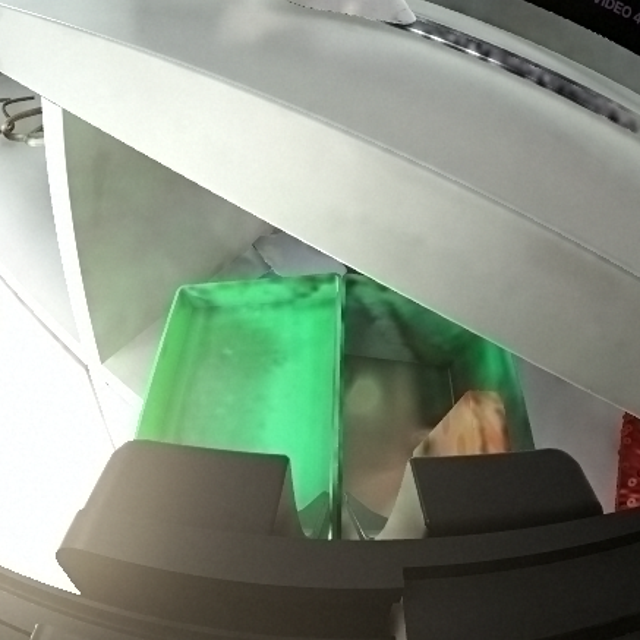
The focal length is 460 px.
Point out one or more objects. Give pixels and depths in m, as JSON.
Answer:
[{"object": "drawer", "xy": [27, 331], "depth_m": 0.339}]

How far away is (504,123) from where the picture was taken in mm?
127

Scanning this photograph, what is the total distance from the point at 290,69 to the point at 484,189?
6.9cm

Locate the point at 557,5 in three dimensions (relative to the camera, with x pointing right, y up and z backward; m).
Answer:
(0.160, 0.206, -0.223)

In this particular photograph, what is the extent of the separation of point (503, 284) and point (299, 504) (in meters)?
0.109

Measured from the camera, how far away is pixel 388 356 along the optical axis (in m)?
0.257

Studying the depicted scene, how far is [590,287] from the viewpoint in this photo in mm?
86

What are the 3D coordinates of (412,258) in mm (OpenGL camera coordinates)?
(22, 14, -106)

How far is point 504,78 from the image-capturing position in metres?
0.183

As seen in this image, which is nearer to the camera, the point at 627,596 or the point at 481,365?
the point at 627,596

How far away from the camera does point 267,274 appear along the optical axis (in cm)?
35.3

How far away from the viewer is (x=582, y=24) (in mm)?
222

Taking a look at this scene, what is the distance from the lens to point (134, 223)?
0.228 metres

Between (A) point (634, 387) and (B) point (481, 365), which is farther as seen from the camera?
(B) point (481, 365)

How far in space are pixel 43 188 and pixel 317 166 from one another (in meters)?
0.380

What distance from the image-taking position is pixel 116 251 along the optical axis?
227 mm

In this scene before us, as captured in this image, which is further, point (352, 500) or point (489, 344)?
point (489, 344)

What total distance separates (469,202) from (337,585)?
0.261 feet
